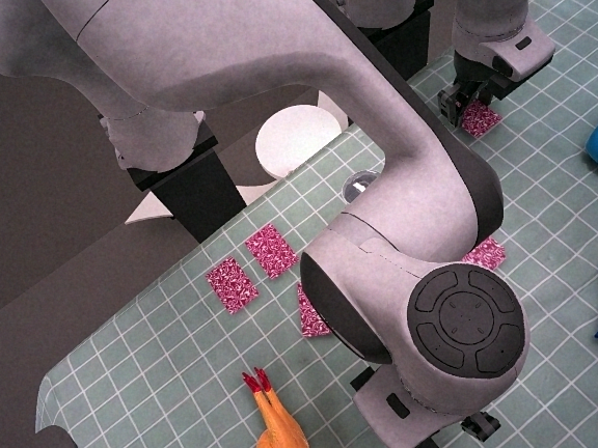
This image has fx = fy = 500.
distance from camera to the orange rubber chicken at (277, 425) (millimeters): 638
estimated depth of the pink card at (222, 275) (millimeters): 817
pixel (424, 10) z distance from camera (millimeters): 979
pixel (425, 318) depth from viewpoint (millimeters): 304
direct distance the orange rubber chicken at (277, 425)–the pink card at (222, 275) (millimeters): 269
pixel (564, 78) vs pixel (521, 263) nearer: pixel (521, 263)
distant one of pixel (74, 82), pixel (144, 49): pixel (74, 82)
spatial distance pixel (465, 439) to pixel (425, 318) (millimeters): 444
